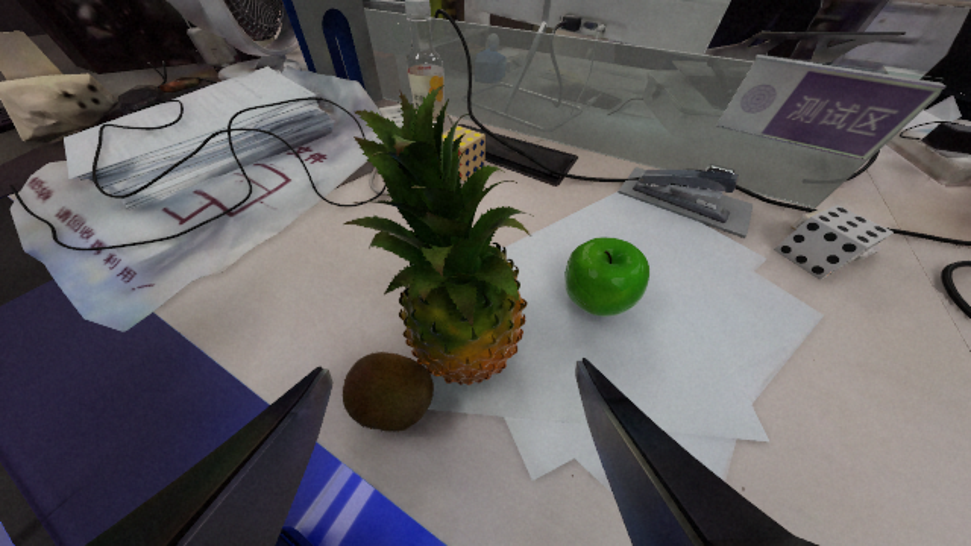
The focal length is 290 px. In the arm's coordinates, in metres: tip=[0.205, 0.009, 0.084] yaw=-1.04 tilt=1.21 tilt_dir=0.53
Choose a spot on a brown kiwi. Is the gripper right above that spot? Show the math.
Brown kiwi: pixel (367, 395)
Going straight down, the gripper lands at: (465, 454)
Error right in the picture ≈ -0.069 m
Error up in the picture ≈ 0.031 m
Picture right, in the arm's axes = (cos(yaw), sin(yaw)) = (cos(-1.04), sin(-1.04)) = (0.506, -0.862)
Picture up, in the arm's axes = (-sin(yaw), cos(yaw)) = (0.862, 0.506)
Move = error right * picture right + error up * picture up = -0.069 * (0.506, -0.862) + 0.031 * (0.862, 0.506) = (-0.008, 0.075) m
Goal = tip + move = (0.205, 0.009) + (-0.008, 0.075) = (0.197, 0.084) m
Distance to move = sqrt((-0.008)^2 + 0.075^2) = 0.075 m
Lined up (within 0.02 m)? 0.075 >= 0.02, so no
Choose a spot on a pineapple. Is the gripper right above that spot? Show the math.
Pineapple: pixel (478, 335)
Going straight down, the gripper lands at: (465, 454)
Error right in the picture ≈ 0.012 m
Error up in the picture ≈ 0.050 m
Picture right, in the arm's axes = (cos(yaw), sin(yaw)) = (cos(-1.04), sin(-1.04)) = (0.506, -0.862)
Picture up, in the arm's axes = (-sin(yaw), cos(yaw)) = (0.862, 0.506)
Move = error right * picture right + error up * picture up = 0.012 * (0.506, -0.862) + 0.050 * (0.862, 0.506) = (0.049, 0.015) m
Goal = tip + move = (0.205, 0.009) + (0.049, 0.015) = (0.254, 0.024) m
Distance to move = sqrt(0.049^2 + 0.015^2) = 0.051 m
Lined up (within 0.02 m)? 0.051 >= 0.02, so no
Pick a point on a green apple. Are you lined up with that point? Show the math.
Green apple: pixel (604, 272)
Going straight down, the gripper lands at: (465, 454)
Error right in the picture ≈ 0.128 m
Error up in the picture ≈ 0.129 m
Picture right, in the arm's axes = (cos(yaw), sin(yaw)) = (cos(-1.04), sin(-1.04)) = (0.506, -0.862)
Picture up, in the arm's axes = (-sin(yaw), cos(yaw)) = (0.862, 0.506)
Move = error right * picture right + error up * picture up = 0.128 * (0.506, -0.862) + 0.129 * (0.862, 0.506) = (0.176, -0.045) m
Goal = tip + move = (0.205, 0.009) + (0.176, -0.045) = (0.381, -0.036) m
Distance to move = sqrt(0.176^2 + (-0.045)^2) = 0.182 m
Lined up (within 0.02 m)? 0.182 >= 0.02, so no
